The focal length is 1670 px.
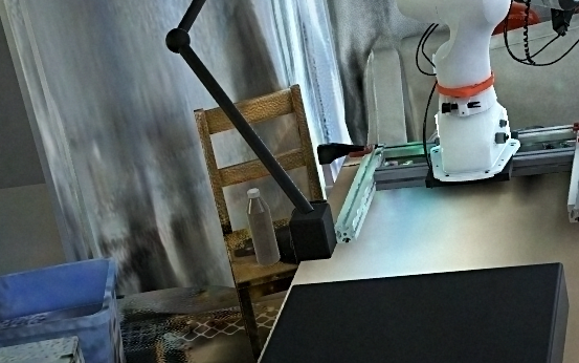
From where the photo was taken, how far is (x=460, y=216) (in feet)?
10.757

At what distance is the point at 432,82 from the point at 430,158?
93.6 centimetres

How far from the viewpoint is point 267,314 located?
471.9 centimetres

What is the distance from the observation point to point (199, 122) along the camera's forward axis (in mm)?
4404

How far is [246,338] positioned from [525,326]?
2042mm

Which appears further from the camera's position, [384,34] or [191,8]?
[384,34]

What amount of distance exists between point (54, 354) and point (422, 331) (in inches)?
63.85

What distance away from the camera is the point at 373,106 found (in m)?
4.319

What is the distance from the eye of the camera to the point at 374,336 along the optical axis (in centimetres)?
271.5

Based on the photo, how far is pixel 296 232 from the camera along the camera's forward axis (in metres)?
3.217

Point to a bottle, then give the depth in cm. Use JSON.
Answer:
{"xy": [265, 251], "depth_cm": 425.6}

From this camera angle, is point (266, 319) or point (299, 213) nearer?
point (299, 213)

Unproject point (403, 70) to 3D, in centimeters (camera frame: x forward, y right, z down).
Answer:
(455.4, 31.2, -30.2)

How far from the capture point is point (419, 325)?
2.716m

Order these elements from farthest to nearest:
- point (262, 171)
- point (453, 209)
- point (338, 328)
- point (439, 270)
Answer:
point (262, 171) → point (453, 209) → point (439, 270) → point (338, 328)

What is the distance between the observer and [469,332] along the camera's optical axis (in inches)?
104.85

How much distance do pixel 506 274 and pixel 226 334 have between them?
1936 mm

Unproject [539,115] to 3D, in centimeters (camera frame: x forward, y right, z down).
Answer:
(423.3, 63.5, -16.6)
